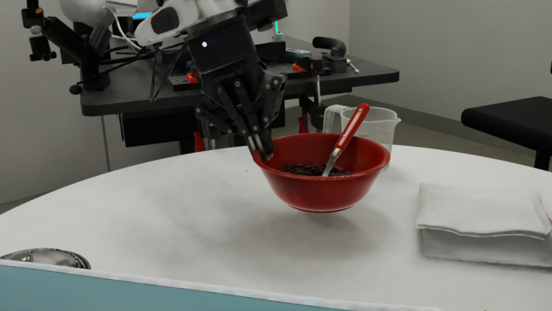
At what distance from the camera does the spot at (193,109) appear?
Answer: ~1.073 m
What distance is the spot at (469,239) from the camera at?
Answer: ~0.634 m
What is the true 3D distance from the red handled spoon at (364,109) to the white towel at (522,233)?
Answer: ~0.254 m
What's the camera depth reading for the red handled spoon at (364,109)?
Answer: ~0.744 m
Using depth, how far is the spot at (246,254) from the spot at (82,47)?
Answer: ~0.585 m
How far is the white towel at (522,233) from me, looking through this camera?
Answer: ~0.586 m
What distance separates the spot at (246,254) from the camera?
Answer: ~0.624 m
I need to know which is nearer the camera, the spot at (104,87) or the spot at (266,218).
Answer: the spot at (266,218)
